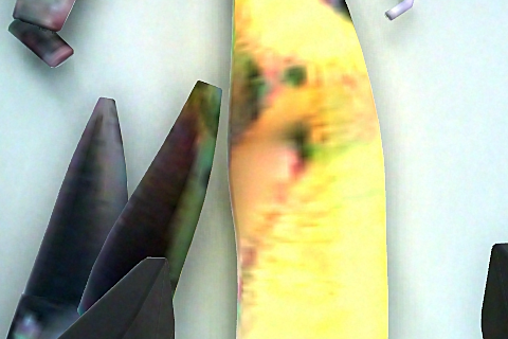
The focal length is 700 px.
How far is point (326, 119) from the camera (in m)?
0.108
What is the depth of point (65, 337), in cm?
6.7
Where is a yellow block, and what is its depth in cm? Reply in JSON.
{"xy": [324, 279], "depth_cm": 10.5}
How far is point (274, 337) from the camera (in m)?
0.104
